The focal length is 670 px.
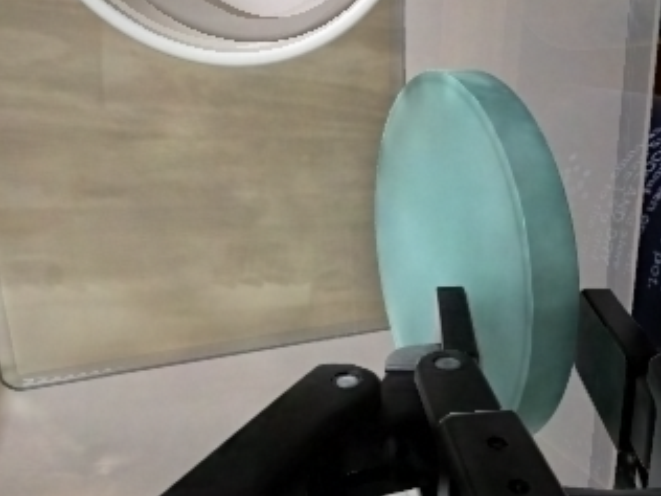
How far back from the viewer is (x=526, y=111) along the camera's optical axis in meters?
0.164

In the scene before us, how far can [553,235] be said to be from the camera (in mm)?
151

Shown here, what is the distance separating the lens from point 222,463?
9.7 cm

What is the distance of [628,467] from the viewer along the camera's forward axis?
0.675ft

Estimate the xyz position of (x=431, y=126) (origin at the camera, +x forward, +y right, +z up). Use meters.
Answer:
(0.195, 0.031, 0.036)

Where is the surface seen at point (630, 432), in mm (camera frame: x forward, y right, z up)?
(129, 60, -36)

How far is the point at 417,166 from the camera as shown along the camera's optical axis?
0.687 feet

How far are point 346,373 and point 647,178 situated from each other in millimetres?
100

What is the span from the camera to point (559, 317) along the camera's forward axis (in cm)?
15.3

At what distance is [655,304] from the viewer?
0.511 ft

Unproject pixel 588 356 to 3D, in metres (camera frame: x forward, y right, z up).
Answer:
(0.151, 0.060, -0.025)

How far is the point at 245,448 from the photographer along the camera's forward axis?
100 millimetres

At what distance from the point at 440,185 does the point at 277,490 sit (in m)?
0.119

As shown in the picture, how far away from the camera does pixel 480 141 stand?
0.545 ft
